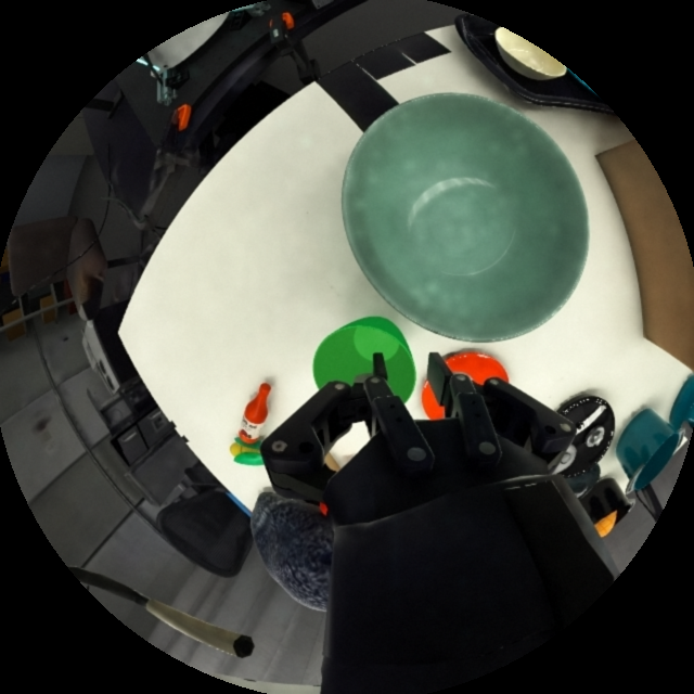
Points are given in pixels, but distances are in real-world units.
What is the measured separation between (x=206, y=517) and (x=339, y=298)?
50.45 inches

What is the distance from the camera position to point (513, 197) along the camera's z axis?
0.145 metres

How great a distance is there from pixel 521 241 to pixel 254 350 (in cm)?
31.1

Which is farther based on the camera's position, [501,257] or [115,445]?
[115,445]

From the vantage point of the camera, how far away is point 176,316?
1.026 ft

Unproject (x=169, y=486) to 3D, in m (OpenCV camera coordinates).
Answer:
(-1.194, 0.938, 1.158)

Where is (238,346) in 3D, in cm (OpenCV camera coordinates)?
(-14.2, -0.1, 29.9)

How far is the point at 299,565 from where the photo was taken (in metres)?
0.242

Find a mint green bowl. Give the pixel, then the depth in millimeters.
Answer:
[461,182], 162 millimeters

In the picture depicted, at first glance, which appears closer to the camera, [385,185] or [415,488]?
[415,488]

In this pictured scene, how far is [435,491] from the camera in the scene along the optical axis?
0.062 m

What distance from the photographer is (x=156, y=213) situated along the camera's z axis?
268 millimetres

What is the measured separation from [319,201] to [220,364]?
253 millimetres

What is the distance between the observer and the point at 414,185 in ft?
0.558

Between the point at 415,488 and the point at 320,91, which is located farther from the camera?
the point at 320,91

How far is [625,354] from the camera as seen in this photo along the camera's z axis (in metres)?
0.167

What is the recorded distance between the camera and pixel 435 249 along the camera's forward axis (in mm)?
191

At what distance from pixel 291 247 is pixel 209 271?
4.82 inches
